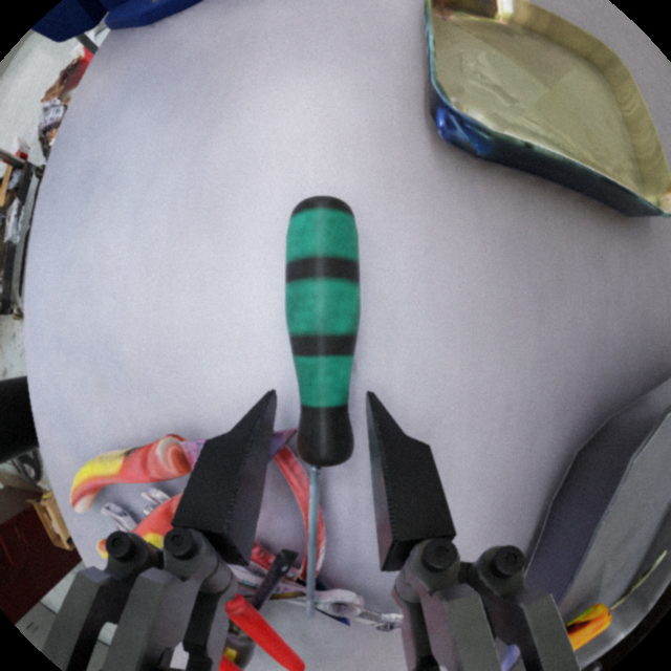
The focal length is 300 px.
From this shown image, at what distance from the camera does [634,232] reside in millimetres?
120

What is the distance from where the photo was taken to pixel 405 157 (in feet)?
0.393

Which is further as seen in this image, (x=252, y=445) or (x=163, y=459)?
(x=163, y=459)

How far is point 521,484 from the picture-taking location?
126 millimetres

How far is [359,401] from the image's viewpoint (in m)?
0.124

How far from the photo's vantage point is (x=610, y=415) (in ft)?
0.408

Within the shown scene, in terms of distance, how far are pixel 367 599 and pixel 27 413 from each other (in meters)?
0.520

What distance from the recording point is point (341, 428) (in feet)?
0.316

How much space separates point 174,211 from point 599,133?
0.894ft

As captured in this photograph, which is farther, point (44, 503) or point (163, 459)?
point (44, 503)

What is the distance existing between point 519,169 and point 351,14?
0.505 ft

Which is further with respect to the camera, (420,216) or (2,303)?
(2,303)

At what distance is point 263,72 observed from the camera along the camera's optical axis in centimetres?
11.8

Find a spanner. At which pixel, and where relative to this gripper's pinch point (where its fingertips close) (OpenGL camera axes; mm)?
(354, 608), offset (15, -113, 2)

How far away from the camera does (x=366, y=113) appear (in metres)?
0.119

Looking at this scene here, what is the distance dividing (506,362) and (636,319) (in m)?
0.117

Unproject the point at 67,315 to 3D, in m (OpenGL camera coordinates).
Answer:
(-0.155, 0.012, -0.123)

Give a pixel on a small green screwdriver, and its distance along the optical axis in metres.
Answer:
(328,306), 0.092 metres

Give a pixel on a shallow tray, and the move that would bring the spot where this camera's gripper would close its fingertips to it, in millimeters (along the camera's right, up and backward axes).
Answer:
(520, 106), offset (114, 156, -9)

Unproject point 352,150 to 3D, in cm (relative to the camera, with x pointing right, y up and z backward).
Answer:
(0.8, 8.6, -12.0)
